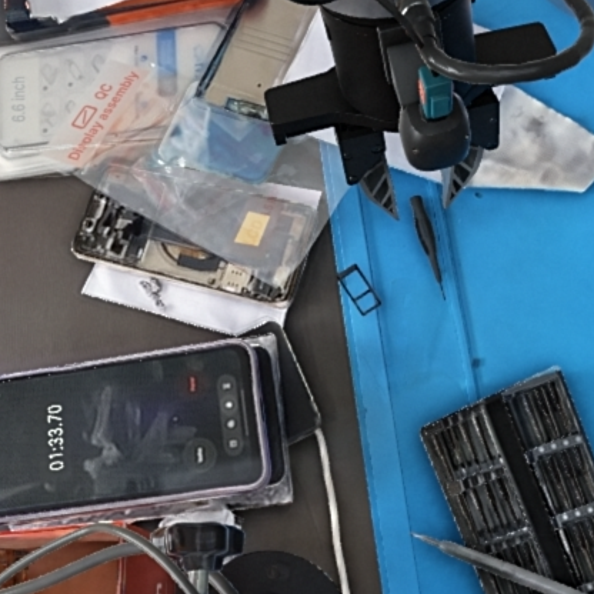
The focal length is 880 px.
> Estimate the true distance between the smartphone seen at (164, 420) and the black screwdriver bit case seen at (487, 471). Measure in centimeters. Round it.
18 cm.
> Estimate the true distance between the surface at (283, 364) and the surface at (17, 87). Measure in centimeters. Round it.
27 cm.
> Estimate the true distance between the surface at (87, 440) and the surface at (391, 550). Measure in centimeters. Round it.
18 cm.
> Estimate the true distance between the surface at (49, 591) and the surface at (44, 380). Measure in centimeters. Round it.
12 cm.
